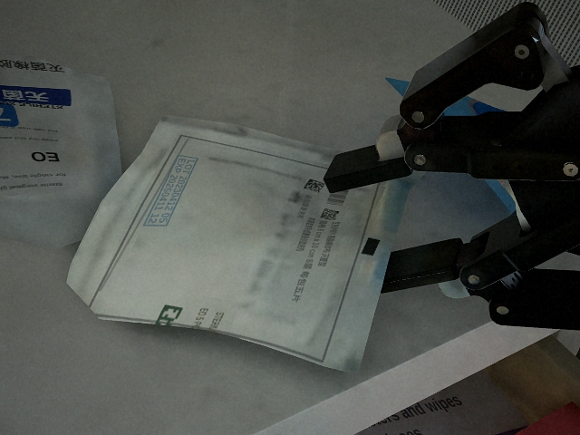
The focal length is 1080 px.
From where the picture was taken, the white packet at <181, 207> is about 481 mm away.
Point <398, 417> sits 611 mm from the camera.
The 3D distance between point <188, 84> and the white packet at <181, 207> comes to 136 mm.
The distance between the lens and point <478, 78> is 391 mm.
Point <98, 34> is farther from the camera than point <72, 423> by 210 mm.
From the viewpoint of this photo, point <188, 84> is 598 mm away.
